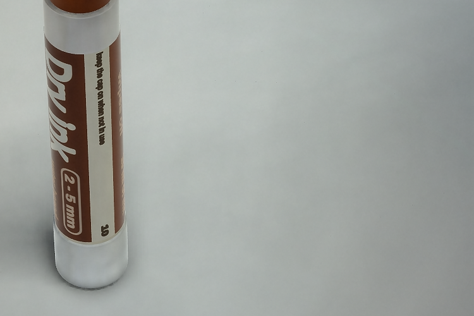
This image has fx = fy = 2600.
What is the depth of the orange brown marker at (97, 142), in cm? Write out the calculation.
True span ≈ 1.7 cm
Edges: (50, 144), (123, 141)
Apparent span = √((123 − 50)² + (144 − 141)²) = 73 px
Distance from the camera = focal length × true span ÷ apparent span = 2600 × 1.7 ÷ 73 = 60.5 cm
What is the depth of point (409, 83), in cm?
68.4
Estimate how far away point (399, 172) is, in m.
0.66
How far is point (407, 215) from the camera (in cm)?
65.3
